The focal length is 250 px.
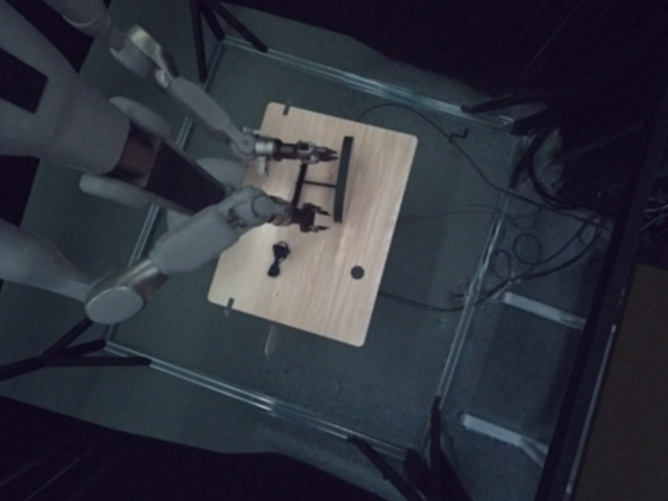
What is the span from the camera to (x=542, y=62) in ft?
4.435

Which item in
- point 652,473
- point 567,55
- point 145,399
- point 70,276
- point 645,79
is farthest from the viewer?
point 145,399

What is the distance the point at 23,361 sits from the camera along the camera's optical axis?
1.155m

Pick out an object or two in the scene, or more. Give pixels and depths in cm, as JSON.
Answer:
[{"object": "black stand", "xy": [340, 182], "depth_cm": 76.8}, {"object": "dark blue bow tie", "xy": [281, 250], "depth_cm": 89.6}]

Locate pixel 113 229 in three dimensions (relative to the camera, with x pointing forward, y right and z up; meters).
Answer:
(1.632, -1.460, 0.136)

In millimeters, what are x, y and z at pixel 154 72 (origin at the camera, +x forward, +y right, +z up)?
(694, -505, 502)

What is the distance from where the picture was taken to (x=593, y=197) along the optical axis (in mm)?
1423

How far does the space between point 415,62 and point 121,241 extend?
2.232m

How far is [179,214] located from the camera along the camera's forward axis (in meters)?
1.345

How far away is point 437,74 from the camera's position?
5.217 ft

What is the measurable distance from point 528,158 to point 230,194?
1.649 metres

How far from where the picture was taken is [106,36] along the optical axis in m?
0.600

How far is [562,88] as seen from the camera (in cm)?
142.3

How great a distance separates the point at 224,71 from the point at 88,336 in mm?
1956

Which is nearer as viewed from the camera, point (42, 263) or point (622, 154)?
point (42, 263)

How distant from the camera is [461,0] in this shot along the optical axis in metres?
1.219

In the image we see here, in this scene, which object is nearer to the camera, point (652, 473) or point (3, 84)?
point (3, 84)

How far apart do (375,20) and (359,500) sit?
2.705 metres
